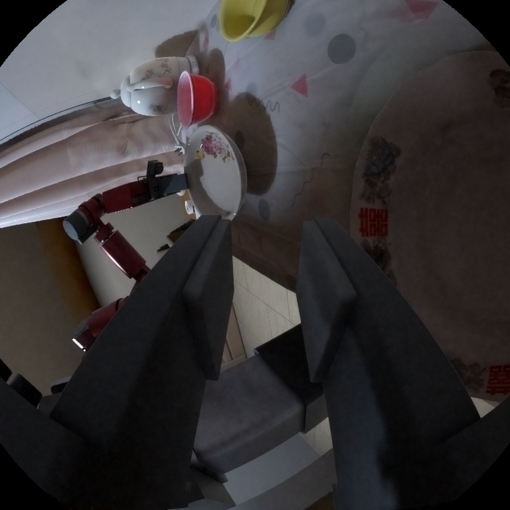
**Measure the gap from the fingertips to the white rose pattern plate at pixel x=215, y=154.
A: 141 mm B: 290 mm**
B

**Lateral offset, tool tip to the point at x=224, y=64?
A: right: 67 mm B: left: 67 mm**
B

**Are my finger tips less than 240 mm off from the point at x=213, y=94?
A: Yes B: No**
B

**In the photo, does the point at x=352, y=236 appear to the left of the hand?
A: Yes B: No**
B

**From the tips of the fingers, how far forward along the approach axis is the point at x=352, y=236?
A: 157 mm B: 326 mm C: 75 mm**
C

